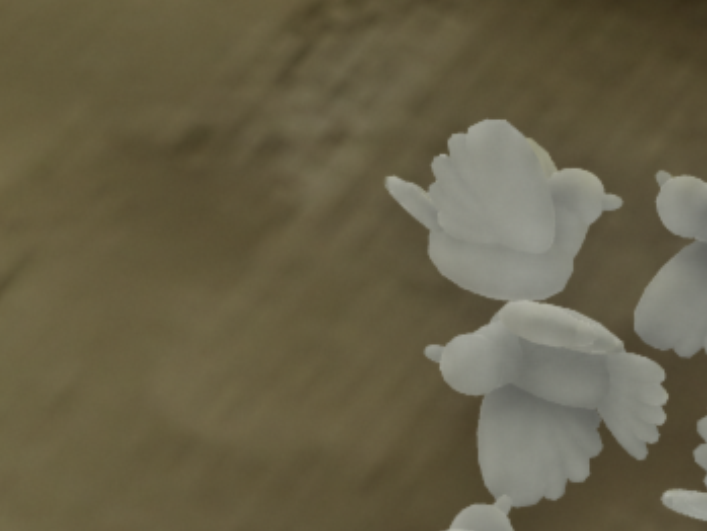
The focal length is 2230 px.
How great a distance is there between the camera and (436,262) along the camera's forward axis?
320 millimetres

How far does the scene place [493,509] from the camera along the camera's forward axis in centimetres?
28.9

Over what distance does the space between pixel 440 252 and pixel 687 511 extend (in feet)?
0.179

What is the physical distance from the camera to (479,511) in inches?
11.35

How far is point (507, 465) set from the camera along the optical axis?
0.303m

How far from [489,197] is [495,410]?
30 mm

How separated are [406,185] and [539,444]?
4.2 centimetres

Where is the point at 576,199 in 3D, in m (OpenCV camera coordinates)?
(0.031, -0.009, 0.314)

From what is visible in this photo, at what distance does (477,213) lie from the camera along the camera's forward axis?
12.30 inches

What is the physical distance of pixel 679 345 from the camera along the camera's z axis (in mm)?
312

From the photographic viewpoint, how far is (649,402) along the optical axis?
0.979 feet

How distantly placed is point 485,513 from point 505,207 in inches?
1.81

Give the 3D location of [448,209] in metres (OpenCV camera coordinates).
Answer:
(0.013, -0.008, 0.313)

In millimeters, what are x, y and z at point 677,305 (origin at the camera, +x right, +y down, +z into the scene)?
(46, 6, 314)

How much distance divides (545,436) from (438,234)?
0.034 meters

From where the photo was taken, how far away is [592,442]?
30.5 centimetres

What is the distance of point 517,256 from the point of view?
313 millimetres

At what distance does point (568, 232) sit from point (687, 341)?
0.023 meters
